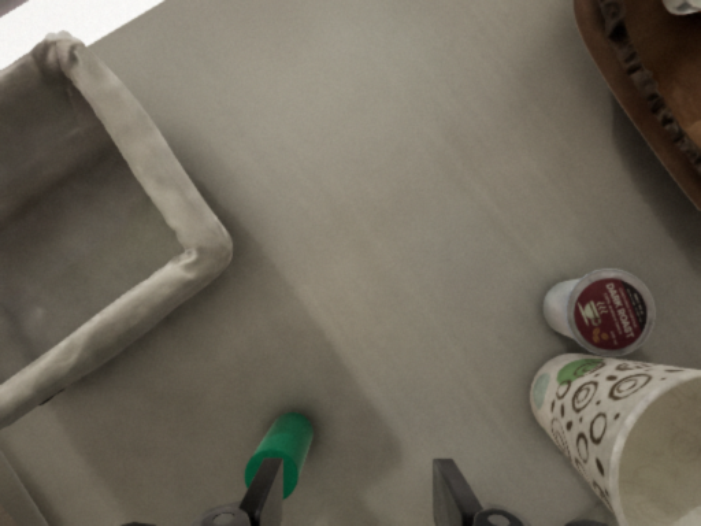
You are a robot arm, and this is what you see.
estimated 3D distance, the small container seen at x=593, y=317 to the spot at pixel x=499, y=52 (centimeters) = 18.9
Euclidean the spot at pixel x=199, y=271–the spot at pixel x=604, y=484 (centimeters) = 20.3
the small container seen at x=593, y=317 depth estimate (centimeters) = 23.0
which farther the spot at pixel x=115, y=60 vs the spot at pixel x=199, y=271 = spot at pixel x=115, y=60
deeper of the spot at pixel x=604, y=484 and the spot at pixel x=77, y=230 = spot at pixel x=77, y=230
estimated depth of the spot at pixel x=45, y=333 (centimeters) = 27.6
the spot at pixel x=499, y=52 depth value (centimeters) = 28.4
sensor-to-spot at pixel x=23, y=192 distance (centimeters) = 26.6
